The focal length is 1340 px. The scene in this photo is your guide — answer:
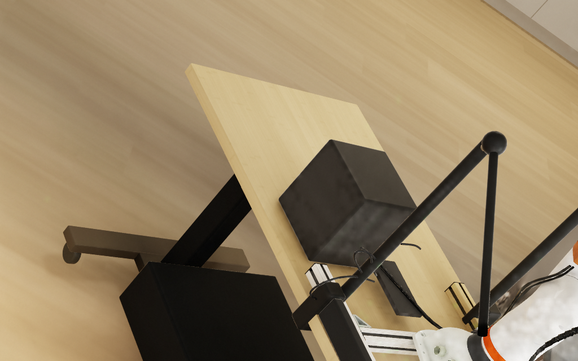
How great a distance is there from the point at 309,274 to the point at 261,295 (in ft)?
2.302

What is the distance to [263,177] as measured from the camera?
3.107 m

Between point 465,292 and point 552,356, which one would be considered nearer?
point 465,292

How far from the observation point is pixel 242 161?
122.19 inches

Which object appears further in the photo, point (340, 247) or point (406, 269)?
point (406, 269)

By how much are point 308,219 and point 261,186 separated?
0.156 meters

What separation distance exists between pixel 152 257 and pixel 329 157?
903 mm

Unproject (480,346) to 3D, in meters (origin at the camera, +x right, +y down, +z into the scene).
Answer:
(0.400, 0.347, 2.802)

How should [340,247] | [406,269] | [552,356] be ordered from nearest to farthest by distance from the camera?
[340,247] < [406,269] < [552,356]

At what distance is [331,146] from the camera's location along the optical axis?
9.725 feet

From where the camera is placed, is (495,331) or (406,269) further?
(406,269)

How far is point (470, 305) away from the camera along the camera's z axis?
3196 mm

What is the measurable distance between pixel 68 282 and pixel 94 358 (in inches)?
9.71

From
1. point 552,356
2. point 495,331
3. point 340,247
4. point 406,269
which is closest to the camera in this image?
point 495,331

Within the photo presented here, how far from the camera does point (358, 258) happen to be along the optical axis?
303.8 cm

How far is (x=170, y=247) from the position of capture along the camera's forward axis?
3.767 metres

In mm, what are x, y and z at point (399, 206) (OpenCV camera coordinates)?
(243, 57, 2946)

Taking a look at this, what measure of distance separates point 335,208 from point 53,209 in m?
1.110

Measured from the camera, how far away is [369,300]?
3.010 m

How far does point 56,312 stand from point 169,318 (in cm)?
33.6

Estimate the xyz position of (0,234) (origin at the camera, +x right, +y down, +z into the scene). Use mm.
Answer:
(-761, 144, 3532)

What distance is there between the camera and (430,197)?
270.0cm

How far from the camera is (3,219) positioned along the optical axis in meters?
3.579
